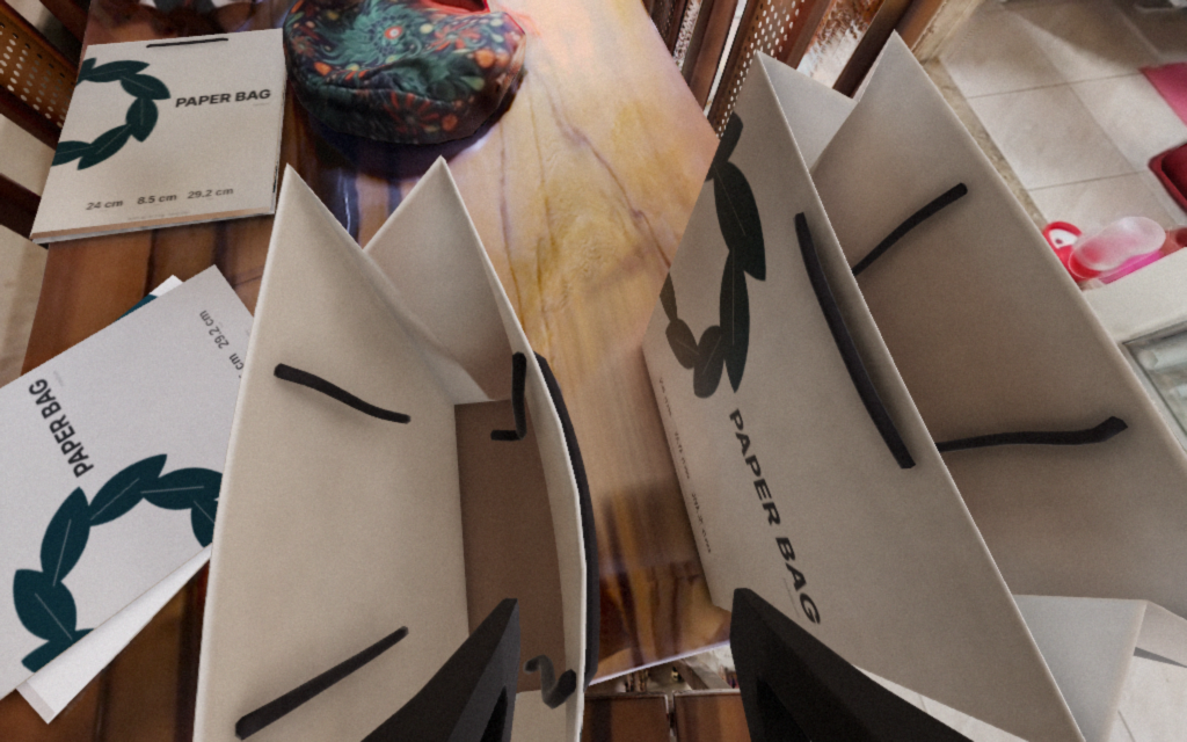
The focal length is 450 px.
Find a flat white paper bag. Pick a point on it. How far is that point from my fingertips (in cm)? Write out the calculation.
Where the fingertips would meet: at (624, 618), depth: about 9.3 cm
Flat white paper bag: at (198, 140), depth: about 51.9 cm
Ahead = object depth - fingertip depth = 51.9 - 9.3 = 42.6 cm
Right of the fingertips: about -46.0 cm
Down from the fingertips: about -31.6 cm
Total distance = sqrt(ahead^2 + right^2 + down^2) = sqrt(42.6^2 + (-46.0)^2 + (-31.6)^2) = 70.2 cm
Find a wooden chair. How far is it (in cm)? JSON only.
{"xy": [49, 135], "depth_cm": 57.6}
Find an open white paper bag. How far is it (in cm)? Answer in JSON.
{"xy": [970, 470], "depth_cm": 20.3}
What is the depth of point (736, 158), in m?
0.210
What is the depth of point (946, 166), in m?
0.182
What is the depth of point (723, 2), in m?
0.676
